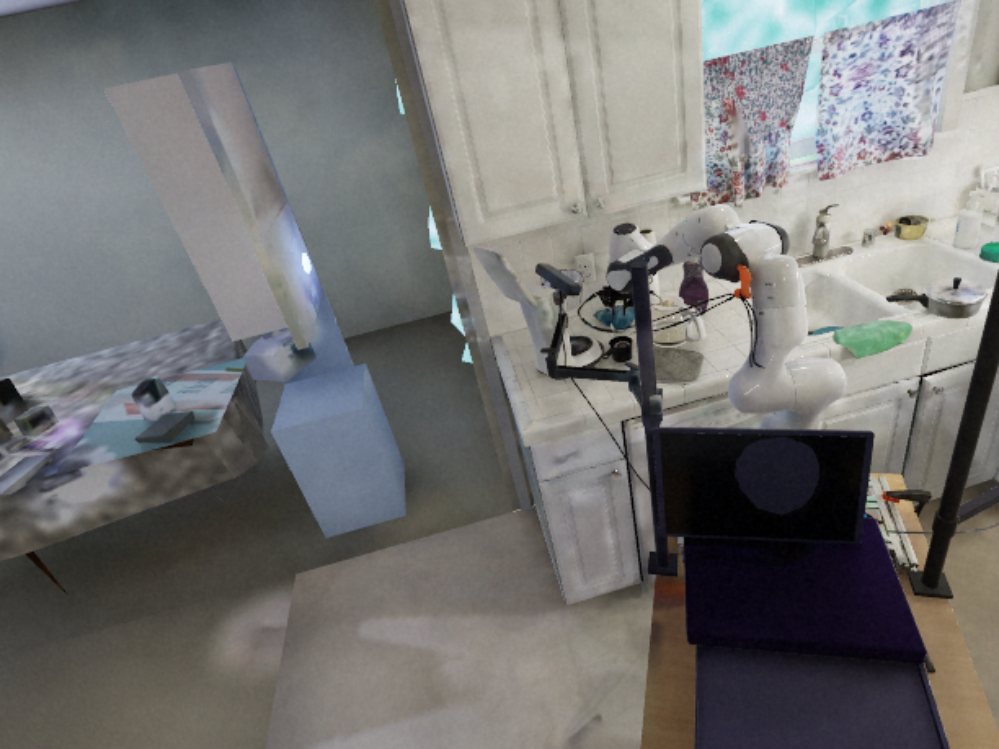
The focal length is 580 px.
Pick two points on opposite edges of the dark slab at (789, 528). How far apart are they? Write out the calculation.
Actual size: about 37.7 cm
Endpoints: (788, 652), (791, 429)
Apparent size = sqrt((791 - 788)^2 + (652 - 429)^2) = 223 px
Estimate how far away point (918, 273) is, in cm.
230.7
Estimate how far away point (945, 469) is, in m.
2.155
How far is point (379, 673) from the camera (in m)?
2.144
